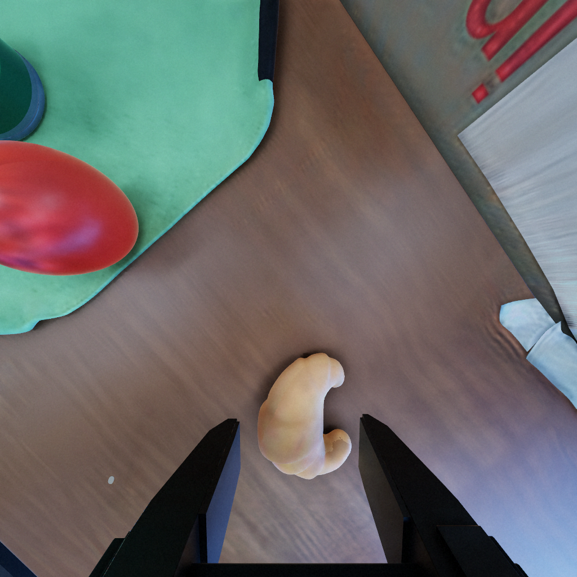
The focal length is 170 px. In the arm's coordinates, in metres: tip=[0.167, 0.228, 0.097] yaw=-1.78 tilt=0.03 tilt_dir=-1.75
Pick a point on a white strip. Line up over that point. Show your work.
White strip: pixel (556, 366)
Where the gripper would land: (295, 399)
Error right in the image ≈ 0.151 m
Error up in the image ≈ 0.019 m
Image right, in the arm's axes = (cos(yaw), sin(yaw)) = (cos(-1.78), sin(-1.78)) = (-0.208, -0.978)
Image up, in the arm's axes = (-sin(yaw), cos(yaw)) = (0.978, -0.208)
Move = error right × image right + error up × image up = 0.151 × (-0.208, -0.978) + 0.019 × (0.978, -0.208) = (-0.013, -0.152) m
Goal = tip + move = (0.167, 0.228) + (-0.013, -0.152) = (0.154, 0.076) m
Distance to move = √((-0.013)² + (-0.152)²) = 0.153 m
Lined up before moving (within 0.02 m)? 0.153 ≥ 0.02, so no
